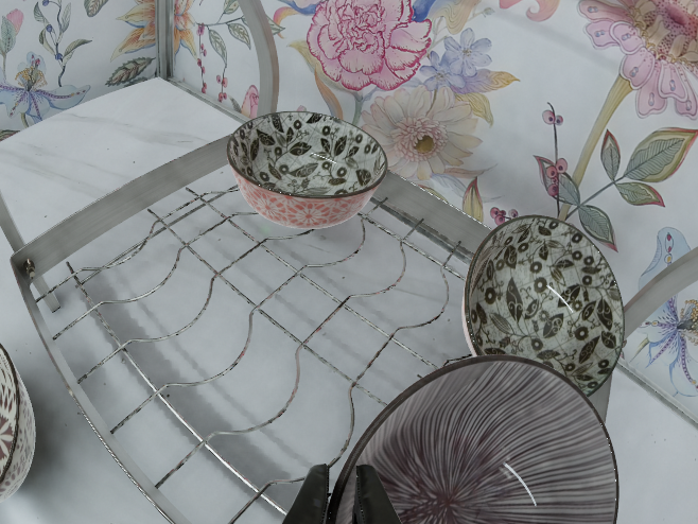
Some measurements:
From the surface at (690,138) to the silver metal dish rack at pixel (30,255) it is 52cm.
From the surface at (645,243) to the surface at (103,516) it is 48cm.
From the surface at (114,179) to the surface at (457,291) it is 38cm.
